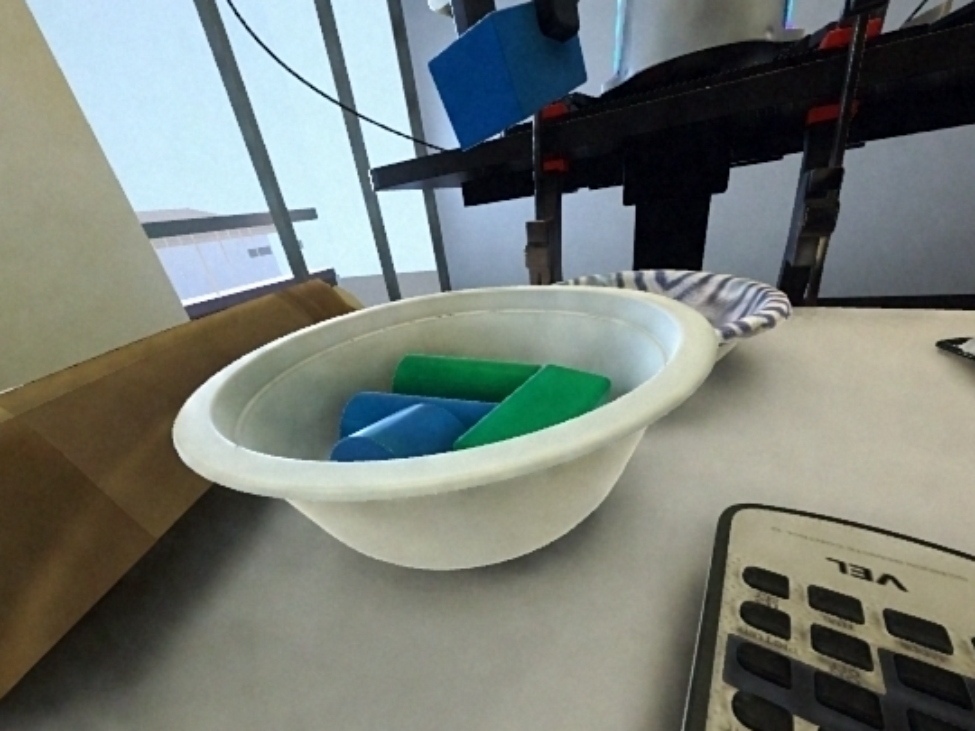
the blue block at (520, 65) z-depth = 12.7 centimetres
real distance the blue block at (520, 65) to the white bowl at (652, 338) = 10.2 centimetres
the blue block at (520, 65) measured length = 4.9 centimetres
